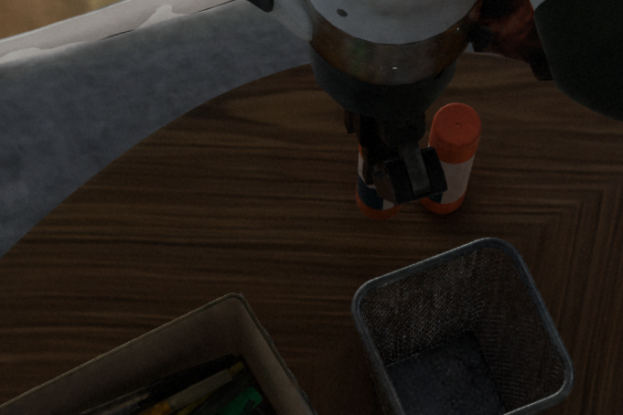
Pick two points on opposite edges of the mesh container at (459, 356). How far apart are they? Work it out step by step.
Actual size ≈ 10.8 cm
Edges: (370, 379), (548, 312)
Apparent size = √((548 − 370)² + (379 − 312)²) = 190 px
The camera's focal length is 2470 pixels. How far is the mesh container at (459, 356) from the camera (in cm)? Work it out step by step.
Distance = focal length × actual size / apparent size = 2470 × 10.8 / 190 = 140.4 cm
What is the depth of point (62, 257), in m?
1.435
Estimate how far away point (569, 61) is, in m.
1.039
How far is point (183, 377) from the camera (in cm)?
135.4
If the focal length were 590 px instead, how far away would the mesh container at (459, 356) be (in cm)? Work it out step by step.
Distance = focal length × actual size / apparent size = 590 × 10.8 / 190 = 33.5 cm
